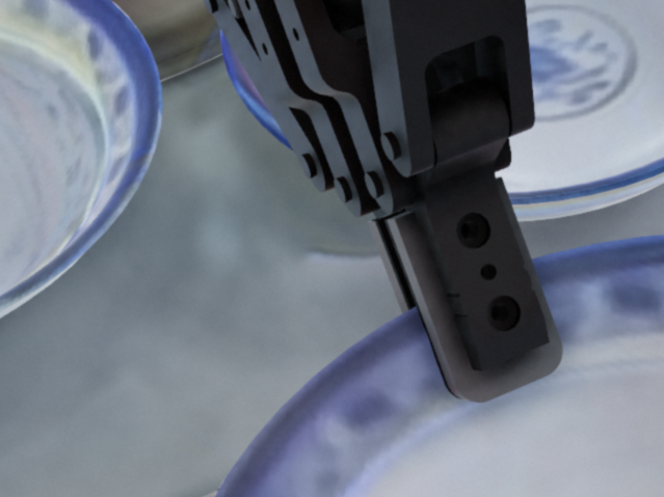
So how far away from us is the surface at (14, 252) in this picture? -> approx. 60.2cm
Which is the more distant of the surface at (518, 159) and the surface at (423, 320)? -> the surface at (518, 159)
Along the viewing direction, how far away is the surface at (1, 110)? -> approx. 64.4cm
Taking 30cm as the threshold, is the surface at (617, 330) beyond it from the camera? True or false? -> true
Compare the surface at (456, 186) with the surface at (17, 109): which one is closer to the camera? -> the surface at (456, 186)
